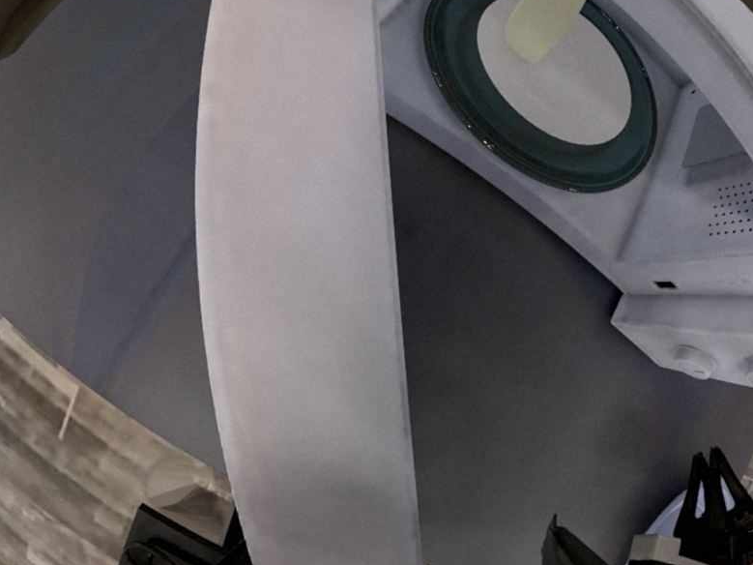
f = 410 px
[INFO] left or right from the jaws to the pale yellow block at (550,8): right
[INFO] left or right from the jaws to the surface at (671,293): right
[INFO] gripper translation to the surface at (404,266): right by 0.1 cm / up by 1.0 cm / forward by 26.8 cm
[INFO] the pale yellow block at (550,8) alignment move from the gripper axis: right by 10.4 cm / up by 21.9 cm
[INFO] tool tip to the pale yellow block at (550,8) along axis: 22.1 cm
